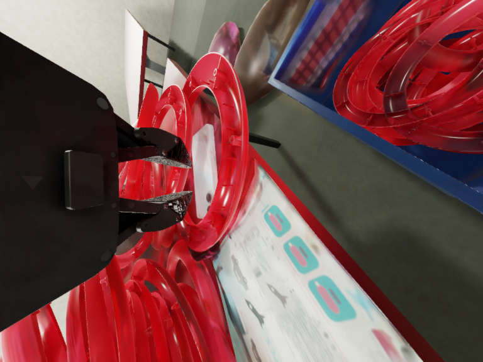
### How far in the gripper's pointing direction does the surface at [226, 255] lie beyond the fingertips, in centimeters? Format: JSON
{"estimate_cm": 2.2}

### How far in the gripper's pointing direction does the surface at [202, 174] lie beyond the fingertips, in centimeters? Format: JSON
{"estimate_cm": 5.4}

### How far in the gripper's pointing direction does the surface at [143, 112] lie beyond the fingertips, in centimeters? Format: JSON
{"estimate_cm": 2.9}

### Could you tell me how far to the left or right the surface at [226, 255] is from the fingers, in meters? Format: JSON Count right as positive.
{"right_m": 0.047}

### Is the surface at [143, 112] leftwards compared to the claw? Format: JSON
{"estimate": true}

